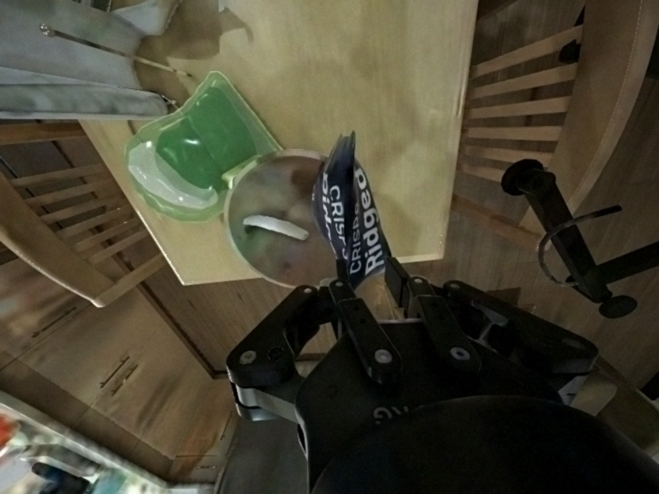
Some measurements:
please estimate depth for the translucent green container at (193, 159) That's 324 mm.
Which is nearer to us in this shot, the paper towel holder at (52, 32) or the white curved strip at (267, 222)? That would be the paper towel holder.
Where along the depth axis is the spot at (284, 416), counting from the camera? The depth is 73 mm.
